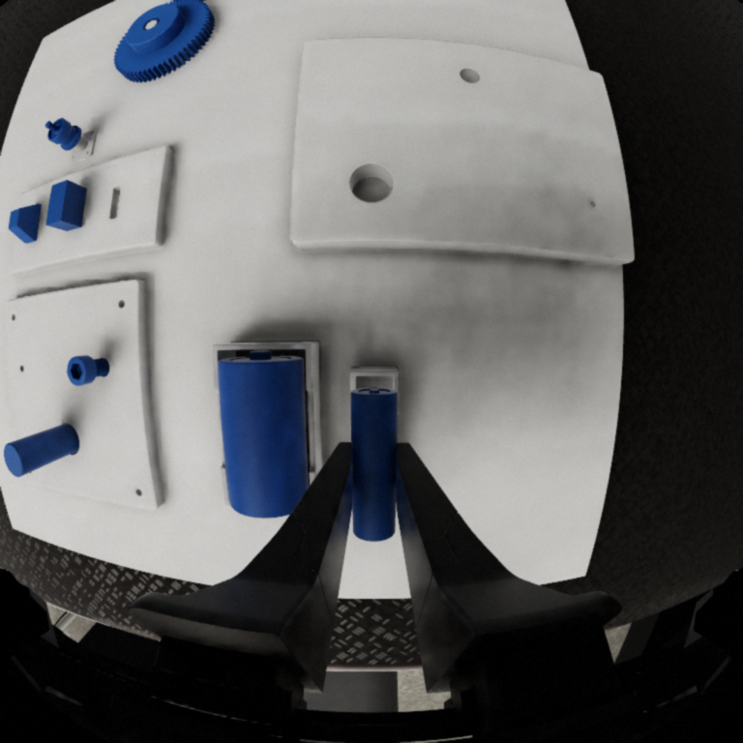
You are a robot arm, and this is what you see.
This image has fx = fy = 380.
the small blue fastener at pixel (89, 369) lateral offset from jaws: left by 12.1 centimetres
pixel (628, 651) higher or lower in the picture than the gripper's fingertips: lower
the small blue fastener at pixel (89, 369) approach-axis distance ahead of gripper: 2.4 centimetres
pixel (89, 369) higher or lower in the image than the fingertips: higher
